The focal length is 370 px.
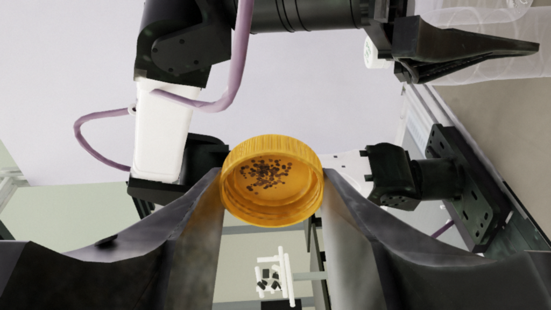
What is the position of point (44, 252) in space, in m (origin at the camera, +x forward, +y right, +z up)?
(0.037, -0.023, -0.010)

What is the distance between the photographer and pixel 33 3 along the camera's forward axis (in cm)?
67.3

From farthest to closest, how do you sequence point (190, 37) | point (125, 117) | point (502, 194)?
point (125, 117), point (502, 194), point (190, 37)

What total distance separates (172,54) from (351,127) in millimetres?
660

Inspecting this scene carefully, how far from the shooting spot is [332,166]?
508 millimetres

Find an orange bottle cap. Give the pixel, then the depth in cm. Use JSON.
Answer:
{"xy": [262, 189], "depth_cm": 15.5}

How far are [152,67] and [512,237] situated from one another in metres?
0.469

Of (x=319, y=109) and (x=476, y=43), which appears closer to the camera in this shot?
(x=476, y=43)

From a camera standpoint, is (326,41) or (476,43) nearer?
(476,43)

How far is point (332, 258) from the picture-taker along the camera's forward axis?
0.127 meters

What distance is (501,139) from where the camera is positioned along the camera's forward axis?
1.605 feet

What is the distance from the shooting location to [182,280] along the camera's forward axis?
86 mm

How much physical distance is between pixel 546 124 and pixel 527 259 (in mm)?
465

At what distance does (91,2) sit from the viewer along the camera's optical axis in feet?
2.222

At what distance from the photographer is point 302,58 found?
0.765 metres

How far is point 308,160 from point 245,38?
0.288 ft

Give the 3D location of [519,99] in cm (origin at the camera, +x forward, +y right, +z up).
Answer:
(44.9, 29.3, 6.7)

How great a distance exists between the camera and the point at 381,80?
2.646ft
